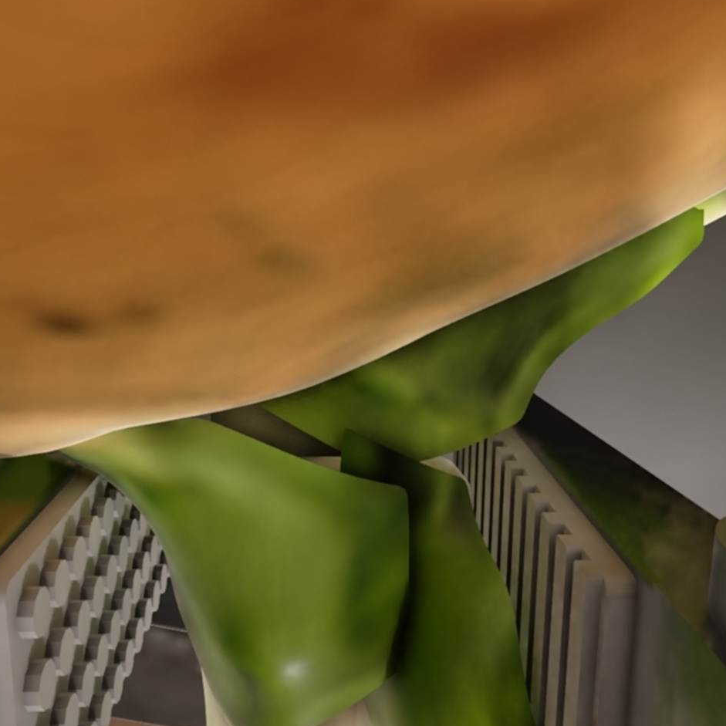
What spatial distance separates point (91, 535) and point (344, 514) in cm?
2.0

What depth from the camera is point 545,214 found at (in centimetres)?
4.2

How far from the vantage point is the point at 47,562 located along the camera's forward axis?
0.179ft

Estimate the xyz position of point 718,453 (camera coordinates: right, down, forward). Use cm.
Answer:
(8.4, 2.1, 19.2)

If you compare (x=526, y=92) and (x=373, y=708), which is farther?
(x=373, y=708)

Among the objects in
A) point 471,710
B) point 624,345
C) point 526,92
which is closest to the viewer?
point 526,92

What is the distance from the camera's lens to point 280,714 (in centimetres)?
6.3

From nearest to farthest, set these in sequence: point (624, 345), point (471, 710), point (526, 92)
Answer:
point (526, 92) < point (471, 710) < point (624, 345)

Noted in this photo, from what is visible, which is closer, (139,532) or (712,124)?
(712,124)

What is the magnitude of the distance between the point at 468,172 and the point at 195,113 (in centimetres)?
1.3

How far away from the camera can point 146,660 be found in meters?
0.21

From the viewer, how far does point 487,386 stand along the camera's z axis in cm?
7.3

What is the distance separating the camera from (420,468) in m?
0.07

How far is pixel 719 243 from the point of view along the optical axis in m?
0.18

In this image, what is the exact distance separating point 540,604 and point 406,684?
0.044 feet

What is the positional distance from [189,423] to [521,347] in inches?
1.26

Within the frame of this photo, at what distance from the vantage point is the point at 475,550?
66mm

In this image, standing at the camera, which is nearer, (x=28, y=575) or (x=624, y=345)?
(x=28, y=575)

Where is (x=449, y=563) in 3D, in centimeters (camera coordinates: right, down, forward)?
(0.7, 1.7, 6.6)

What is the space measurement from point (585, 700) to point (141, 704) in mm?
195

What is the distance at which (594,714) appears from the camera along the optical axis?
0.05m

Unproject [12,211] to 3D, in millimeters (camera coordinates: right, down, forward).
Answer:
(-16, -7, 37)

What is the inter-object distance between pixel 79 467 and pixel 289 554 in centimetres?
2.1
